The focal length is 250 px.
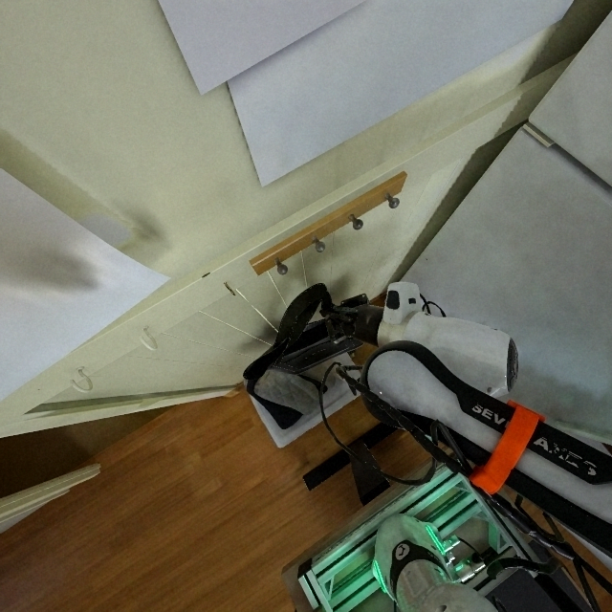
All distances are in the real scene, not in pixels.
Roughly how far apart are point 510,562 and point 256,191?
34.92 inches

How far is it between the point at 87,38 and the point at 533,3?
486mm

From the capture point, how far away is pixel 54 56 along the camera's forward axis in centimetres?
15.1

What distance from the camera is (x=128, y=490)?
1388 mm

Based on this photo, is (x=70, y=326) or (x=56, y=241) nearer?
(x=56, y=241)

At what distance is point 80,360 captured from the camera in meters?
0.40

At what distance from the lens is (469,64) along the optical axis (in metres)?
0.33

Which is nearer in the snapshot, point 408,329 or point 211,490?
point 408,329

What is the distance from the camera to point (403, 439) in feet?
4.43

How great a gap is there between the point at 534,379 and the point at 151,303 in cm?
105.2

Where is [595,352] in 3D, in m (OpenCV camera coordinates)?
(0.656, 0.105, 0.558)

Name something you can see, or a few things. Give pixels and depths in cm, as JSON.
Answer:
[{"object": "black bag", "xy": [295, 346], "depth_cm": 108.9}]

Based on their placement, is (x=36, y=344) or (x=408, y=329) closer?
(x=36, y=344)

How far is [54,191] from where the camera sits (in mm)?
208

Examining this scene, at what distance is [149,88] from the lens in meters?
0.19

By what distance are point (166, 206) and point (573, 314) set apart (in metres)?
0.82

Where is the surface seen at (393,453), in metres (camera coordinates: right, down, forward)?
(0.475, 0.802, 1.336)

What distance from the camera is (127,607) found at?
1.24 metres
